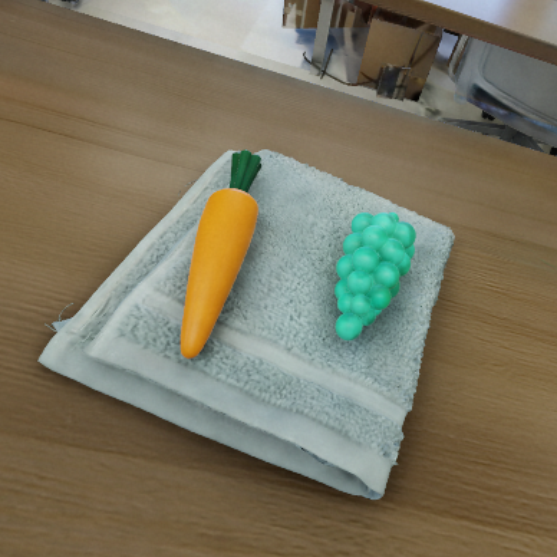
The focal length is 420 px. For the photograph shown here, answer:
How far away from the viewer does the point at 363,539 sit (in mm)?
213

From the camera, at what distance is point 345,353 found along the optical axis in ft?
0.757

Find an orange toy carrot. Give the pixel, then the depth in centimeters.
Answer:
(231, 214), 24.4 centimeters

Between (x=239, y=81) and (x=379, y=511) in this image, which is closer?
(x=379, y=511)

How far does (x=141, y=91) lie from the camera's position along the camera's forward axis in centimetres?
37.0

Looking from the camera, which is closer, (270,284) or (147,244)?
(270,284)

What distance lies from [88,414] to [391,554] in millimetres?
151

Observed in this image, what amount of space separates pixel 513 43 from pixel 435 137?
12.4 centimetres

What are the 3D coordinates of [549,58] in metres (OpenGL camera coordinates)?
(0.215, 0.175, -0.265)

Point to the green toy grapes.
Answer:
[373, 253]

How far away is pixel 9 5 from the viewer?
1.374 feet

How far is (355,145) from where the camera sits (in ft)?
1.182

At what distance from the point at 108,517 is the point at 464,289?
0.732 feet

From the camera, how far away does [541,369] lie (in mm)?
257

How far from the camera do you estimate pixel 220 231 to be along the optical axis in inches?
9.44

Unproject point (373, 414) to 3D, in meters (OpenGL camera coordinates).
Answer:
(0.048, -0.061, -0.211)

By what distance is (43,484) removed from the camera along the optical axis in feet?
0.732

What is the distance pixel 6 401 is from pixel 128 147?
17.6 cm

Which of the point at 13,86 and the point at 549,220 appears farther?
the point at 13,86
